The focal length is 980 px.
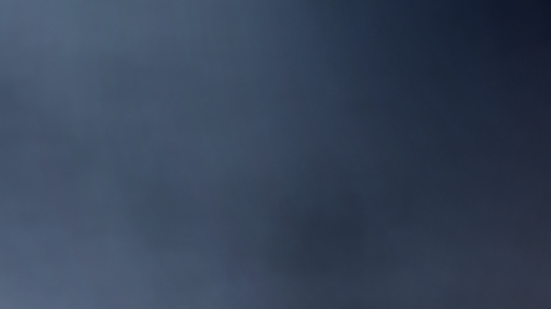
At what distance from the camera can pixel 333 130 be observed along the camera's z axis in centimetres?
8.7

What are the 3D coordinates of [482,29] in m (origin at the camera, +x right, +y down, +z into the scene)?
(0.019, -0.011, 0.087)

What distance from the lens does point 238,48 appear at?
88 mm

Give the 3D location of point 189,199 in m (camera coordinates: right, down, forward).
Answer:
(-0.008, 0.004, 0.087)

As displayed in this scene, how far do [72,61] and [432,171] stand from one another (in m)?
0.03

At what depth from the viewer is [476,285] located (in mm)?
85

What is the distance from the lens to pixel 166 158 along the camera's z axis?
0.286 feet

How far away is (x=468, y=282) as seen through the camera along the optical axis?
0.280 feet

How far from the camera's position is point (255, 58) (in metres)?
0.09

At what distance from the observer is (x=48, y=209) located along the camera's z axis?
0.09 meters

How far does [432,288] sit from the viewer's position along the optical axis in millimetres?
86

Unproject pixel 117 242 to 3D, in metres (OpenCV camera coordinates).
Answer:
(-0.014, 0.008, 0.087)

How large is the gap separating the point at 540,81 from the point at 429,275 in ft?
0.07

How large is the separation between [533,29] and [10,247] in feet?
0.16

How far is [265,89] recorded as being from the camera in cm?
8.8

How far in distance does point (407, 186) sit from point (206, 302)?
2.0 centimetres

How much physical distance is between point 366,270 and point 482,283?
1.0cm
